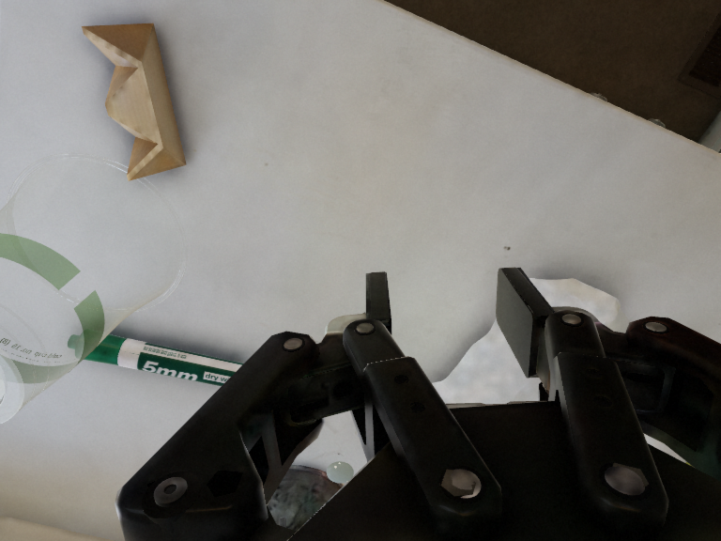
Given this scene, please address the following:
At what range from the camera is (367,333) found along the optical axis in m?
0.122

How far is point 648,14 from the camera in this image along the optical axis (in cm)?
114.7

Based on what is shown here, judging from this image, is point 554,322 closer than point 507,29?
Yes

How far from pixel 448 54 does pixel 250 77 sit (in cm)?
9.1

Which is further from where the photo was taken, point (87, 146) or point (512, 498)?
point (87, 146)

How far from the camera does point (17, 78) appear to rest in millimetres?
220

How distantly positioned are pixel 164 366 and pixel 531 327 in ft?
0.736

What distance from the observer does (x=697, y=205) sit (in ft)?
0.810

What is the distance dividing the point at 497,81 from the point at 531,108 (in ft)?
0.071

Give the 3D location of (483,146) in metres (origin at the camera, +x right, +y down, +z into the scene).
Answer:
(0.060, -0.061, 0.233)

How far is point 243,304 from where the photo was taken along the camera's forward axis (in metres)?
0.279

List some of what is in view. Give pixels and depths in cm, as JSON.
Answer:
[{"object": "marker", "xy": [130, 354], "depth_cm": 27.8}]

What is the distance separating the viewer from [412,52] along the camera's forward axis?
0.213m

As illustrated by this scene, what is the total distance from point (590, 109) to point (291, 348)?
19.1cm

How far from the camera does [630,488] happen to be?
69mm

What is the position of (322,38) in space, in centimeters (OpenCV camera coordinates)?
(-1.7, -10.3, 21.1)

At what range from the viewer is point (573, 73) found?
47.83 inches

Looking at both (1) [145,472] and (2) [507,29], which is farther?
(2) [507,29]
